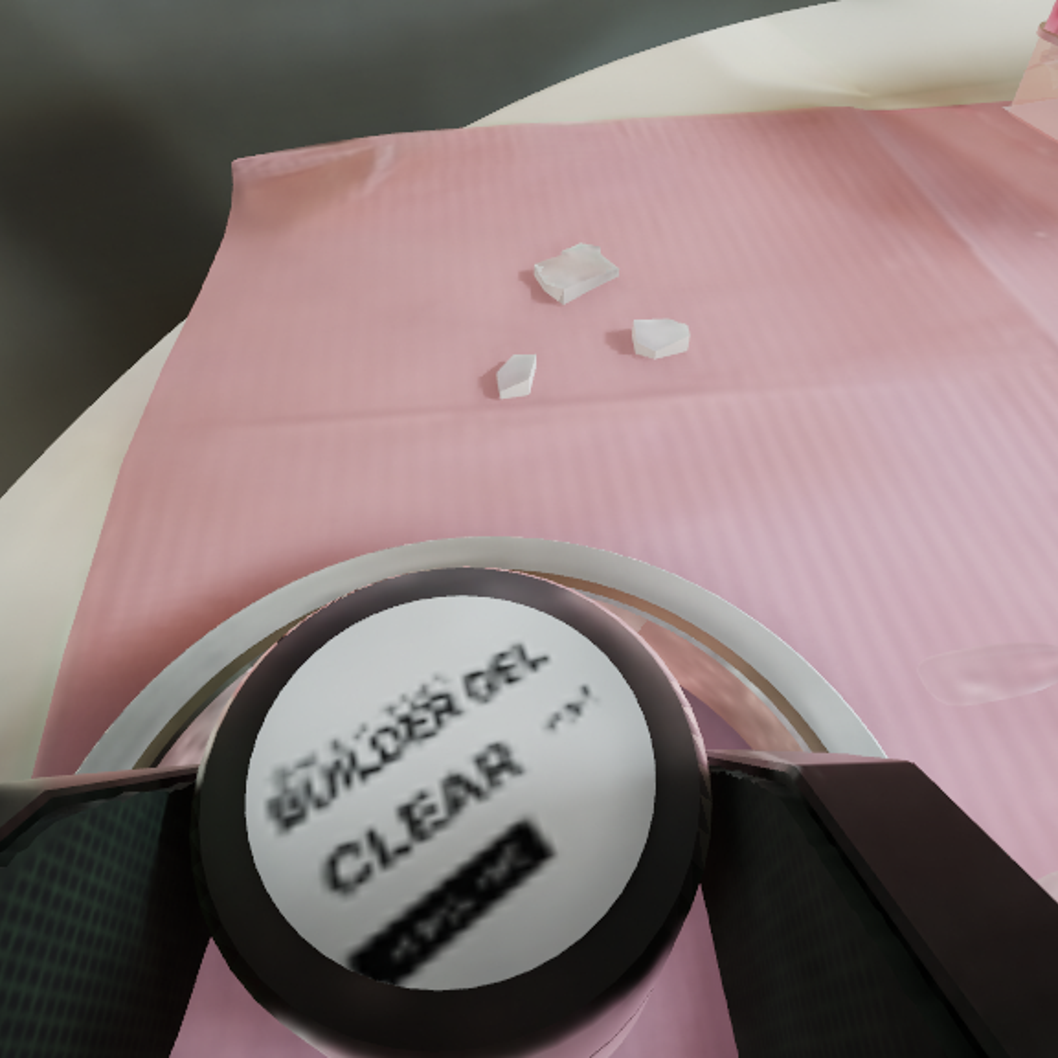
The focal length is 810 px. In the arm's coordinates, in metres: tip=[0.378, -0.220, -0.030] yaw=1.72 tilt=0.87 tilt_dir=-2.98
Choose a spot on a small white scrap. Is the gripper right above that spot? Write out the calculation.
Small white scrap: pixel (572, 269)
Where the gripper would land: (480, 832)
Gap right in the image ≈ 0.013 m
Gap up in the image ≈ 0.119 m
Image right, in the arm's axes = (cos(yaw), sin(yaw)) = (cos(1.72), sin(1.72)) = (-0.149, 0.989)
Image up, in the arm's axes = (-sin(yaw), cos(yaw)) = (-0.989, -0.149)
Move = gap right * image right + gap up * image up = 0.013 * (-0.149, 0.989) + 0.119 * (-0.989, -0.149) = (-0.120, -0.005) m
Goal = tip + move = (0.378, -0.220) + (-0.120, -0.005) = (0.258, -0.225) m
Distance to move = sqrt((-0.120)^2 + (-0.005)^2) = 0.120 m
Lined up (within 0.02 m)? 0.120 >= 0.02, so no
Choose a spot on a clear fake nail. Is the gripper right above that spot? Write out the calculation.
Clear fake nail: pixel (1014, 660)
Where the gripper would land: (480, 832)
Gap right in the image ≈ 0.070 m
Gap up in the image ≈ 0.027 m
Image right, in the arm's axes = (cos(yaw), sin(yaw)) = (cos(1.72), sin(1.72)) = (-0.149, 0.989)
Image up, in the arm's axes = (-sin(yaw), cos(yaw)) = (-0.989, -0.149)
Move = gap right * image right + gap up * image up = 0.070 * (-0.149, 0.989) + 0.027 * (-0.989, -0.149) = (-0.037, 0.065) m
Goal = tip + move = (0.378, -0.220) + (-0.037, 0.065) = (0.341, -0.155) m
Distance to move = sqrt((-0.037)^2 + 0.065^2) = 0.075 m
Lined up (within 0.02 m)? 0.075 >= 0.02, so no
